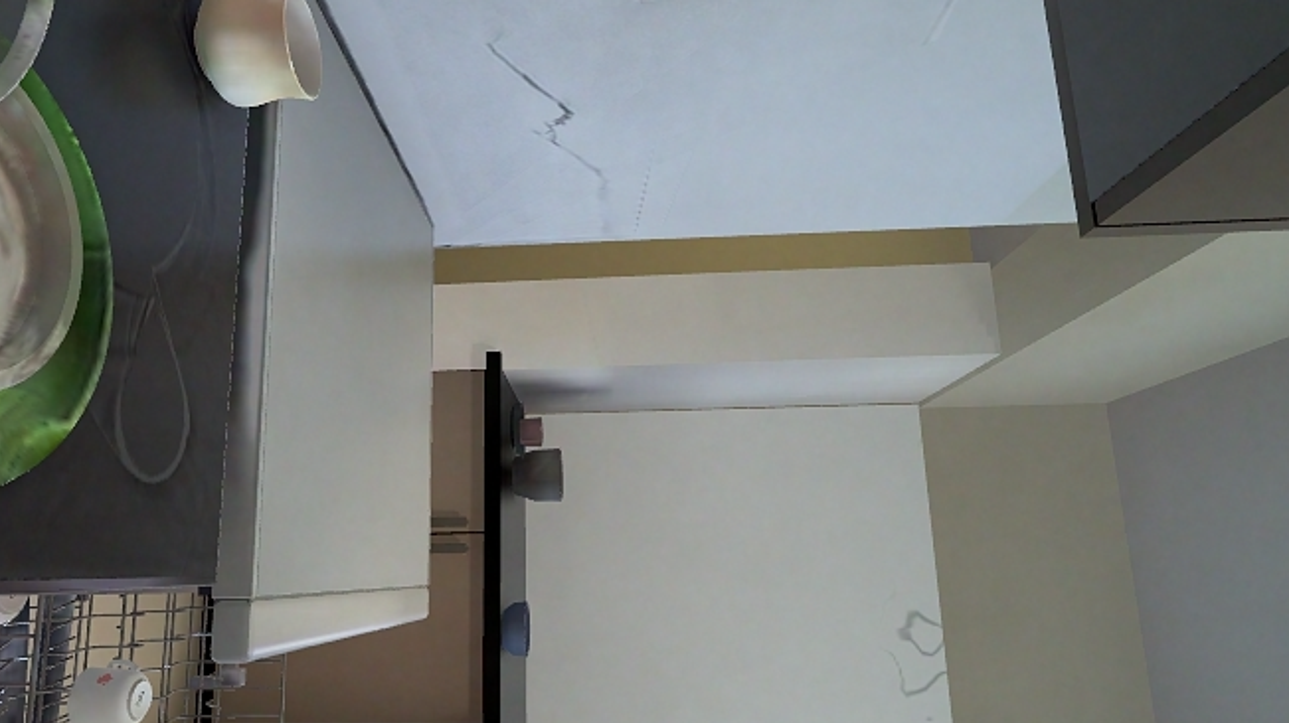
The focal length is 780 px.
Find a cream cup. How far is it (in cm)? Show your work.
Location: (244, 66)
Edges: (196, 53), (319, 53)
Apparent size = 319 − 196 = 123 px
Actual size ≈ 8.5 cm
Depth = focal length × actual size / apparent size = 780 × 8.5 / 123 = 53.9 cm
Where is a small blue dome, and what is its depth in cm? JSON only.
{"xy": [515, 633], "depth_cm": 196.2}
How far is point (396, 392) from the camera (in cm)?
99.7
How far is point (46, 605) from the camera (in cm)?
88.6
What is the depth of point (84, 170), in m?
0.36
